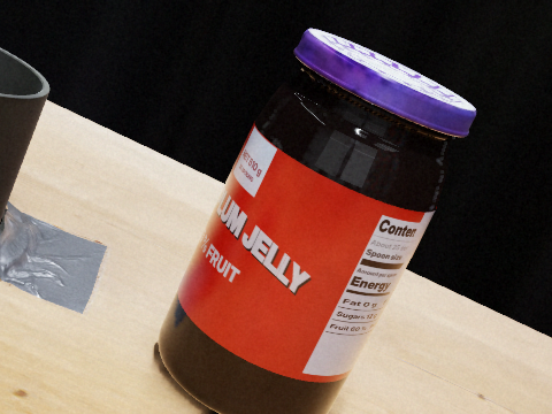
Between point 93,213 and the jelly jar at 337,260, which is at greater depth?
A) point 93,213 B) the jelly jar at 337,260
=> A
Quick one: depth of point 59,225?
A) 0.19 metres B) 0.41 metres
=> B
How far away from the viewer does point 275,135 sit?
A) 0.30 metres B) 0.20 metres
=> A
